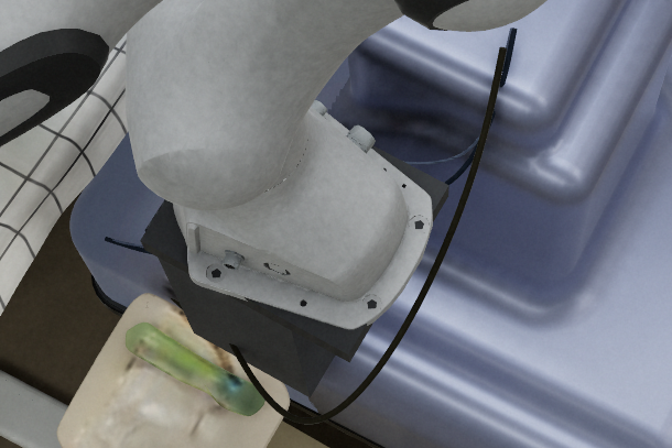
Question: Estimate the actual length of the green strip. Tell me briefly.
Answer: 0.17 m, roughly.

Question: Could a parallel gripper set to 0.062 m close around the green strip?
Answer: Yes

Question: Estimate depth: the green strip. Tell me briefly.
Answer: 1.88 m or so.

